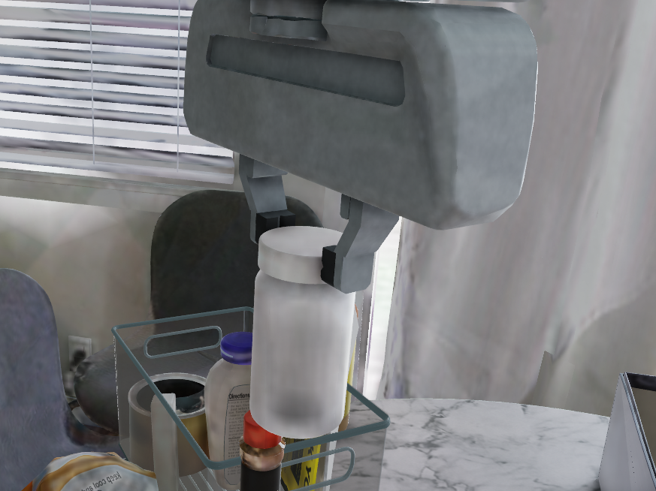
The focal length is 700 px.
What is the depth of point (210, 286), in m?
1.647
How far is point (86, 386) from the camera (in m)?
1.331
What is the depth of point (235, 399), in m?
0.596
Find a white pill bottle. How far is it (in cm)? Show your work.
Pixel: (281, 390)
Opposite edges: (251, 351), (349, 360)
Size in pixels = √((349 - 251)² + (360 - 351)²) = 98 px
True size ≈ 4.8 cm
Depth = focal length · true size / size in pixels = 700 · 4.8 / 98 = 34.3 cm
